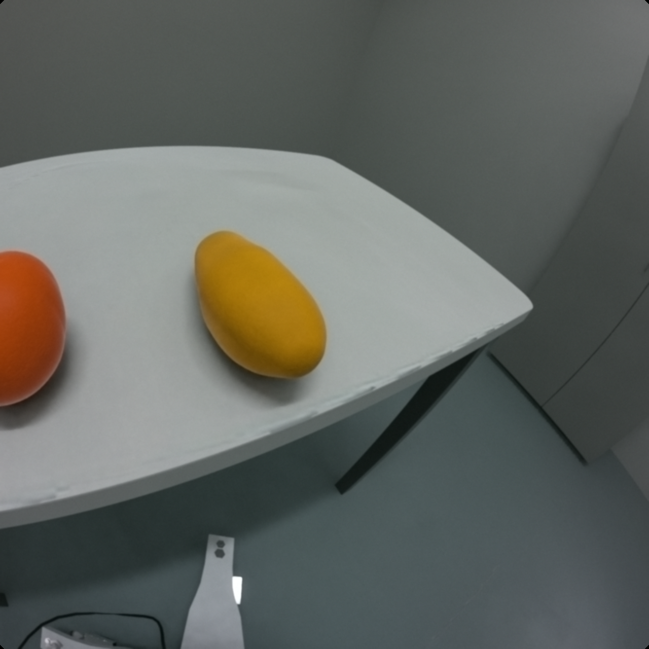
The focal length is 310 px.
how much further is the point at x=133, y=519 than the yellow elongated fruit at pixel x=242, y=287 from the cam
0.47 m.
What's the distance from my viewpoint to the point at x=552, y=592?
0.64 m.
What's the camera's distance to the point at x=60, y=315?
0.12 m.
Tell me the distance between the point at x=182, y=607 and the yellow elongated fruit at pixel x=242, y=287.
0.84 m.
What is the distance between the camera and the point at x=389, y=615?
0.59 m.
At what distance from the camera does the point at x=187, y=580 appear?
0.55 m.
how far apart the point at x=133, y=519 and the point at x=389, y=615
0.74 m.
